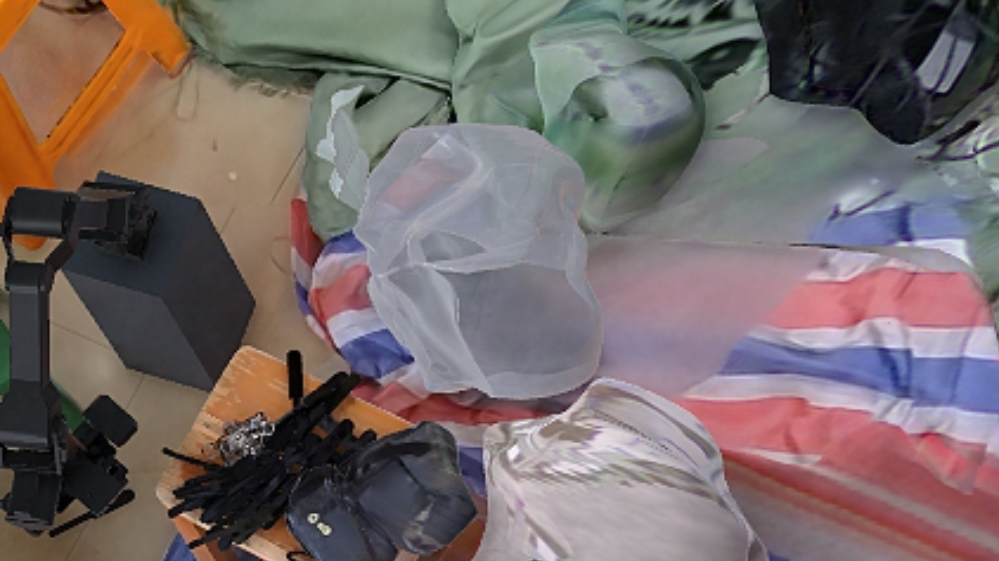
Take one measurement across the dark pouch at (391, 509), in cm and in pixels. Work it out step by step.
Physical size ≈ 23.7 cm
Edge pixels: (286, 558), (462, 478)
Apparent size = √((462 − 286)² + (558 − 478)²) = 193 px
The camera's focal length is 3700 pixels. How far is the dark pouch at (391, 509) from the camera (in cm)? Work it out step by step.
Distance from the camera = focal length × physical size ÷ apparent size = 3700 × 23.7 ÷ 193 = 454.4 cm
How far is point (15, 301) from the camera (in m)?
4.272
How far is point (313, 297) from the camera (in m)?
5.019
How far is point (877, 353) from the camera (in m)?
4.926
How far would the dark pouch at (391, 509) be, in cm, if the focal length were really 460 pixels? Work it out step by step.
Distance from the camera = focal length × physical size ÷ apparent size = 460 × 23.7 ÷ 193 = 56.5 cm
